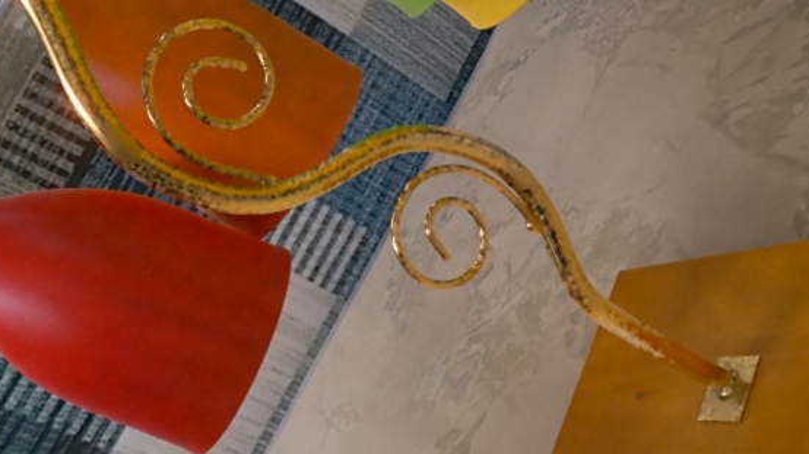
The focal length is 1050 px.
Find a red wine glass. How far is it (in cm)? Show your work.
Pixel: (146, 323)
Edges: (60, 398), (138, 194)
Size in the image = √((138 - 60)² + (398 - 194)²) = 218 px
Actual size ≈ 7.4 cm
Depth = focal length × actual size / size in the image = 1050 × 7.4 / 218 = 35.6 cm
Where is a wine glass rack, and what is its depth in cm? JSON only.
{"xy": [671, 447], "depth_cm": 39.3}
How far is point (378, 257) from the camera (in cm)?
89.1
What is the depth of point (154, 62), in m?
0.293
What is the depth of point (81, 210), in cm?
34.9
